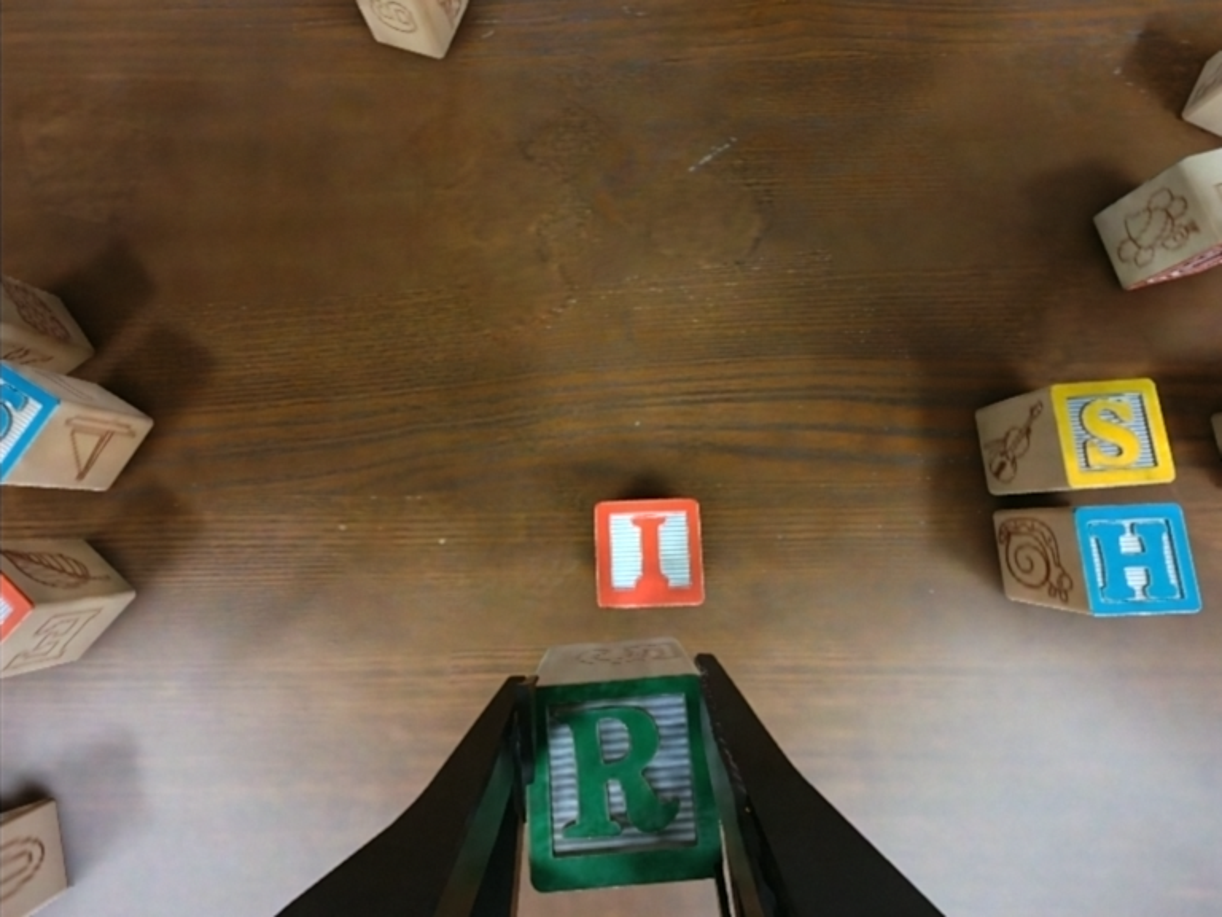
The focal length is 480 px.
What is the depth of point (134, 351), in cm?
17.8
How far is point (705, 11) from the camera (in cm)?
19.3
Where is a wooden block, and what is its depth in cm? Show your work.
Pixel: (1108, 416)
Edges: (1069, 383), (1078, 488)
Size in pixels = sqrt((1078 - 1069)**2 + (488 - 383)**2) = 105 px
Real size ~ 3.0 cm
Depth = focal length * real size / size in pixels = 480 * 3.0 / 105 = 13.7 cm
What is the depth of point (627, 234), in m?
0.180
